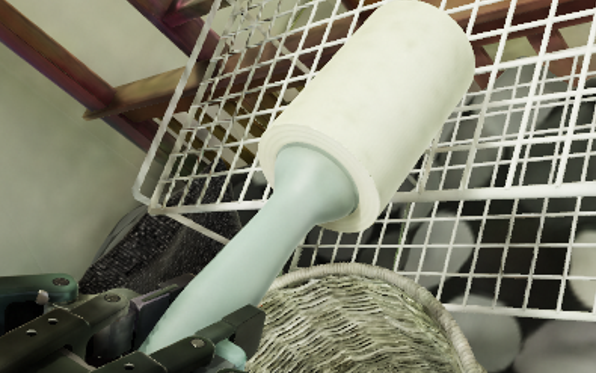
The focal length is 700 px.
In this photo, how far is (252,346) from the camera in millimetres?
264

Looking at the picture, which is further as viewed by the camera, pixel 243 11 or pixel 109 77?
pixel 109 77

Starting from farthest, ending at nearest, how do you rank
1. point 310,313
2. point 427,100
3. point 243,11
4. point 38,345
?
point 243,11 → point 310,313 → point 427,100 → point 38,345

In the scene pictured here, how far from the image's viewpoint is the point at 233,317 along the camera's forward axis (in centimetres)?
25.0

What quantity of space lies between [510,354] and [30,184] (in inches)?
42.31

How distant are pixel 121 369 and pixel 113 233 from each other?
1236mm

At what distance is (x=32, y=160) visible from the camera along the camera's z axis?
1.44 metres

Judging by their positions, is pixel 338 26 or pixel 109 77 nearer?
pixel 338 26

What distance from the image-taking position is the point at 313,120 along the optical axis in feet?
0.95

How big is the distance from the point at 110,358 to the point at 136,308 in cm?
2.0

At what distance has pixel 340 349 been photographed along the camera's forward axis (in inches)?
24.03

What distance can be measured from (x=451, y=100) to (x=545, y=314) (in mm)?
262

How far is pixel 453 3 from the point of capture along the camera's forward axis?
0.85 metres

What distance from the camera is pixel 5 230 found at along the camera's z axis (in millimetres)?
1390

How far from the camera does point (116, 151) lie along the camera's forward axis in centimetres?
158.0

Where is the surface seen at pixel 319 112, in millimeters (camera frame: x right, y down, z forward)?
(9, -30, 292)

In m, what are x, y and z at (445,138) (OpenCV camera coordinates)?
(0.180, -0.058, 0.860)
